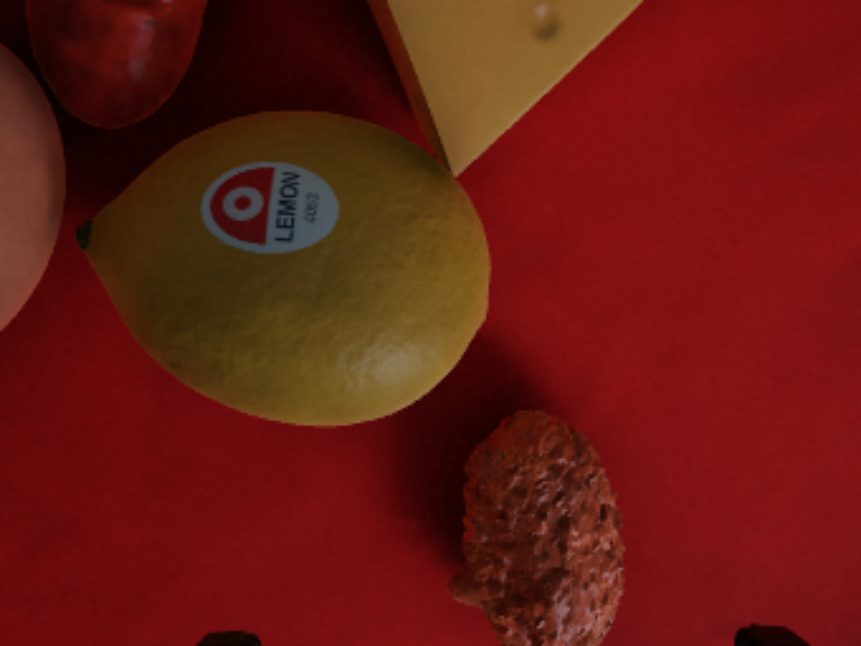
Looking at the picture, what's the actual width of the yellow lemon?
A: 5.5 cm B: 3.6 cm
A: 5.5 cm
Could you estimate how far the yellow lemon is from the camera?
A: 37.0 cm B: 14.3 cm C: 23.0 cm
B: 14.3 cm
